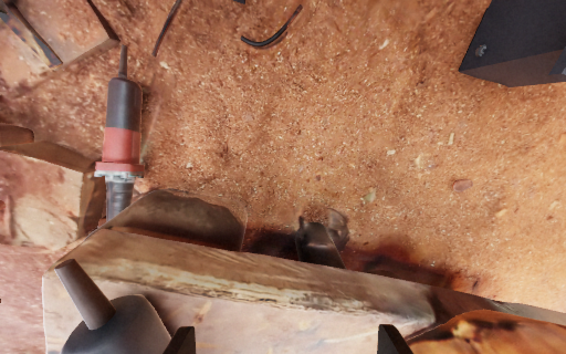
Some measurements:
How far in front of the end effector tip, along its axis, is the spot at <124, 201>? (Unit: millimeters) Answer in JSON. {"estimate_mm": 272}
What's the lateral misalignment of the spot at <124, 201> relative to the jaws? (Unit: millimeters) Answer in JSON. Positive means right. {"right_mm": -310}
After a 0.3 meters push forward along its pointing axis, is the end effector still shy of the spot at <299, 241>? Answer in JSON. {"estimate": true}
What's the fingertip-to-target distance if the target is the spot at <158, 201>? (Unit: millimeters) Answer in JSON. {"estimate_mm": 351}
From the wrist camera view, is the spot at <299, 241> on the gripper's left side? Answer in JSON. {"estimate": false}
